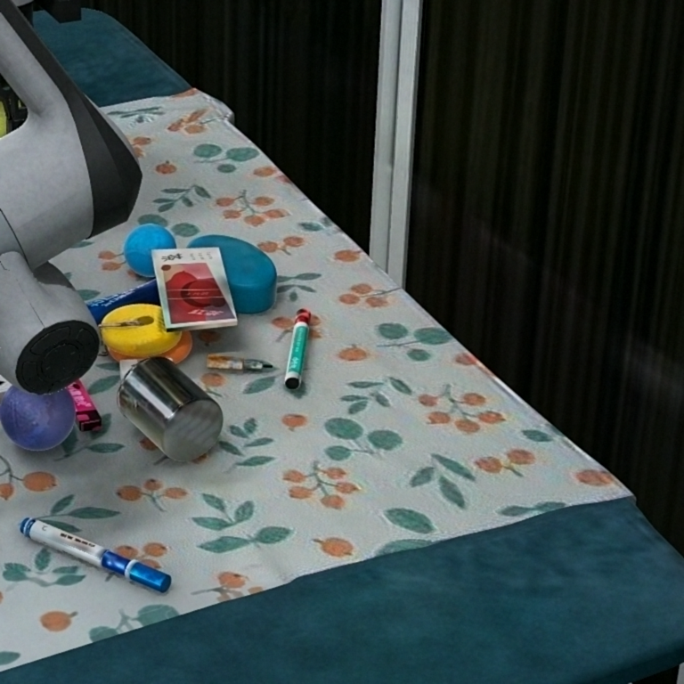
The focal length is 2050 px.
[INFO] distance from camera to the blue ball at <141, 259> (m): 2.0
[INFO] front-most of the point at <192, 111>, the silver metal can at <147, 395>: silver metal can at <147, 395>
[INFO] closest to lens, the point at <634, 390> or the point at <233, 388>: point at <233, 388>
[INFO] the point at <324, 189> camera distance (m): 3.1
